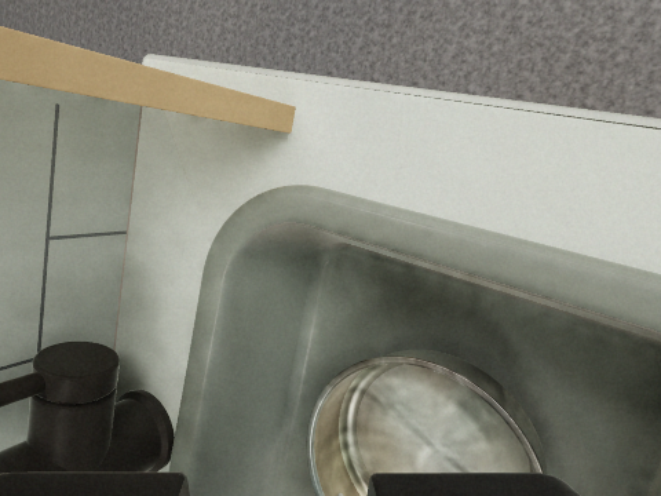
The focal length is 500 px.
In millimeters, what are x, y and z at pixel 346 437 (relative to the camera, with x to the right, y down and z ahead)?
(7, 91, 239)

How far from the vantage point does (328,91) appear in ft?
0.524

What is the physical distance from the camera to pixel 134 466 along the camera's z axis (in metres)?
0.195

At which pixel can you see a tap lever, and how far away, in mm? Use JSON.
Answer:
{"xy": [98, 365], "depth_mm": 174}

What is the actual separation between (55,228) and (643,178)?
0.189m

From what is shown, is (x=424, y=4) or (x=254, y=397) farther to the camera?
(x=424, y=4)

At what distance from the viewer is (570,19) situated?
2.257ft

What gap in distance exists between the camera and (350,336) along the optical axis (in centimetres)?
23.7

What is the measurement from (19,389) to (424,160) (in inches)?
5.78

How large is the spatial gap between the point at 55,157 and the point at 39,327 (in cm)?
6.6

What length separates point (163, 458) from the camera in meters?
0.208

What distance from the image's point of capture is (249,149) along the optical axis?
177 mm

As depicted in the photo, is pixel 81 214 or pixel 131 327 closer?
pixel 81 214

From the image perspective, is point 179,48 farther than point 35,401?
Yes

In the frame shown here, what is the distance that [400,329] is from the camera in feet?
0.736

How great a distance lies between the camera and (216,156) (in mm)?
185

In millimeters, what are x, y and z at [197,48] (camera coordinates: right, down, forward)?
(-274, -410, 1010)

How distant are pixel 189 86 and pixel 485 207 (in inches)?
3.35
